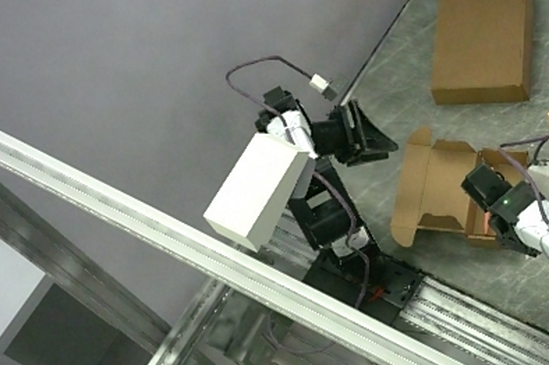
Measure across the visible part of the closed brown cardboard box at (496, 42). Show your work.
True size ≈ 19.8 cm
Opposite edges: (434, 40), (531, 44)
Size in the image = √((531 - 434)² + (44 - 40)²) = 97 px
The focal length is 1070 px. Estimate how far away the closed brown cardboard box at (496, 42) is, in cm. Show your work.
Depth = focal length × true size / size in the image = 1070 × 19.8 / 97 = 218.4 cm
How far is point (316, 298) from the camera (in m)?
0.99
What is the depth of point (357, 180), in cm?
214.4
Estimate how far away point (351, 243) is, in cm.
180.1
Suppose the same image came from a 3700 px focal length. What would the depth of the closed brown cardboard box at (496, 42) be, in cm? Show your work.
Depth = focal length × true size / size in the image = 3700 × 19.8 / 97 = 755.3 cm
